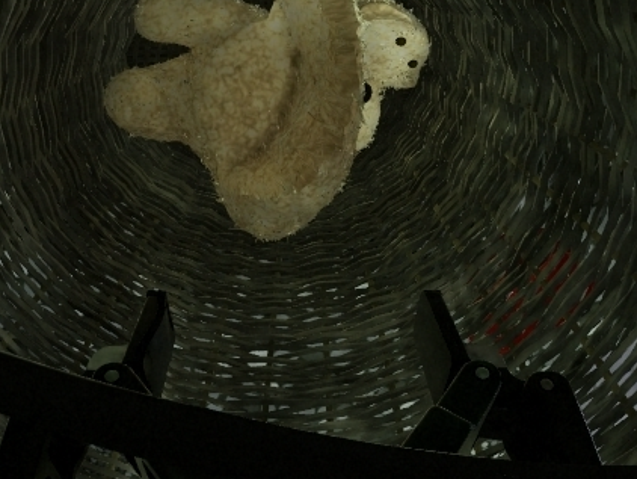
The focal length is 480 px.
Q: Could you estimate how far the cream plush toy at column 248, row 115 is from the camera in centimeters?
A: 23.5
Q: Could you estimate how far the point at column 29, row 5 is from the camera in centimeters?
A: 14.6
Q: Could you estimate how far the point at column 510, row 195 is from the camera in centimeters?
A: 20.0
